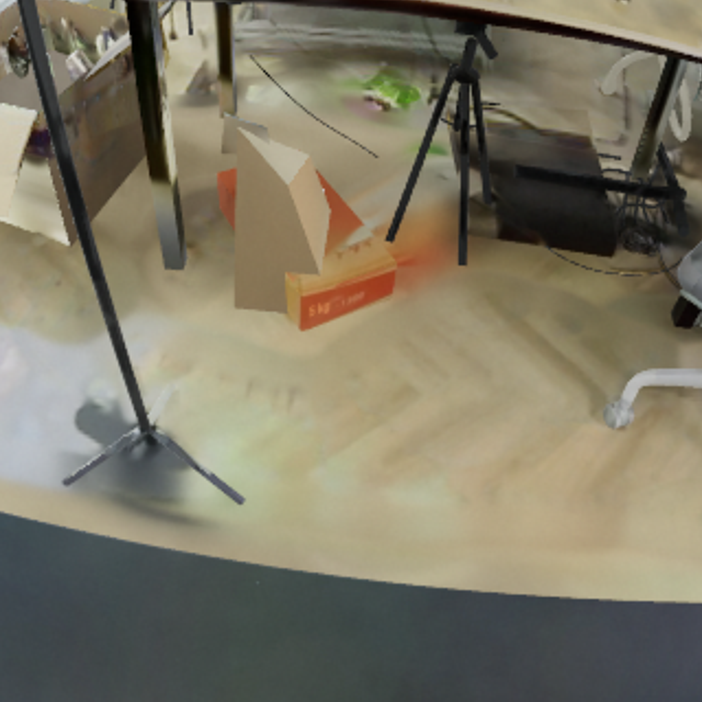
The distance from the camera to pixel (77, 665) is 483 mm.
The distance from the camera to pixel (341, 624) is 527 mm.
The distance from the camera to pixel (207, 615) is 523 mm.
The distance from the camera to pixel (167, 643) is 504 mm.
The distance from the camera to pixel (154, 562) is 547 mm.
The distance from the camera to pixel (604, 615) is 539 mm.
